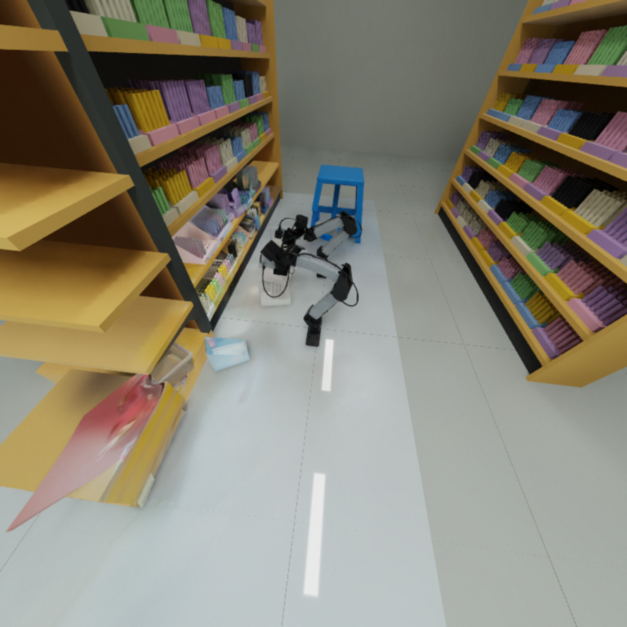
(1) Can you tell how much farther the camera is from the empty blue display box located at 227,353 than from the red flat sheet located at 76,450?
Solution: 45.6 centimetres
(2) What's the depth of the spot at pixel 552,480 in this frame?
Solution: 83.4 centimetres
(3) Work out how far the empty blue display box located at 227,353 is from the red flat sheet located at 76,450.
Solution: 54.5 centimetres
(4) Find the depth of the blue stool located at 357,175.
Solution: 163.5 centimetres
(5) closest to cam between the spot at pixel 14,456 and the spot at pixel 259,222?
Solution: the spot at pixel 14,456
(6) Which has the larger distance to the camera, the spot at pixel 227,91 or the spot at pixel 232,530?
Solution: the spot at pixel 227,91
